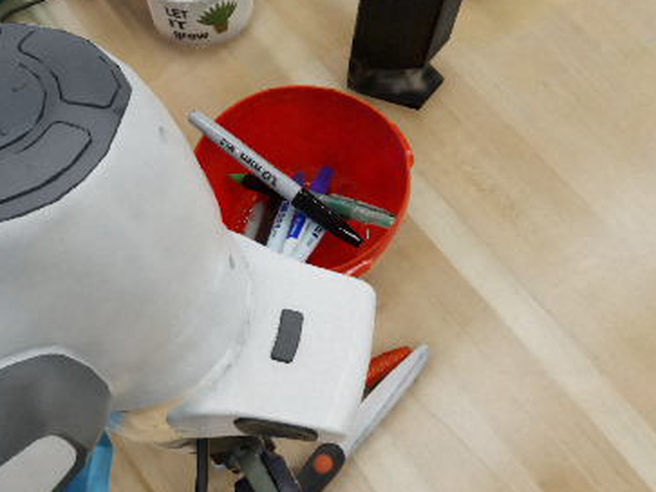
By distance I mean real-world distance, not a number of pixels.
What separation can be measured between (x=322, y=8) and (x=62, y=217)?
53.6cm

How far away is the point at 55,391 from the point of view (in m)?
0.257

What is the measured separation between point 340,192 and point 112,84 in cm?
37.7

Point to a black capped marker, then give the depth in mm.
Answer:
(257, 161), 563 mm

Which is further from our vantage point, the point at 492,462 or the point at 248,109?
the point at 248,109

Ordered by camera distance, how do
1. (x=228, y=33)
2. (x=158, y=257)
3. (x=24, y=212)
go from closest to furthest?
(x=24, y=212), (x=158, y=257), (x=228, y=33)

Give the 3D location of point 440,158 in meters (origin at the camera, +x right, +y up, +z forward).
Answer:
(0.081, 0.063, 0.655)

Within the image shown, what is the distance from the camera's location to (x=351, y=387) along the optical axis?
1.145 ft

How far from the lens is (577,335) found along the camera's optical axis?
23.24 inches

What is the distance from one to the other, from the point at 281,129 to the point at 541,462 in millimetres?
271

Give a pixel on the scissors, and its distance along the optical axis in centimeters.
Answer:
(331, 453), 54.8 centimeters

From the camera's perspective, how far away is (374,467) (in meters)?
0.558

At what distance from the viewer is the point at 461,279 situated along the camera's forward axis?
2.007 feet

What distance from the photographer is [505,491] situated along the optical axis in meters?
0.549

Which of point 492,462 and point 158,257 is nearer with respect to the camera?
point 158,257

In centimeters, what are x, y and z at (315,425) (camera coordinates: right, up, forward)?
(-0.5, -6.6, 34.1)

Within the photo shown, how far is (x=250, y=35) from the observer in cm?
71.5

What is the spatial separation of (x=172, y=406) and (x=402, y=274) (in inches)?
11.93

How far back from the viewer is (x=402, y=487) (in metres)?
0.552
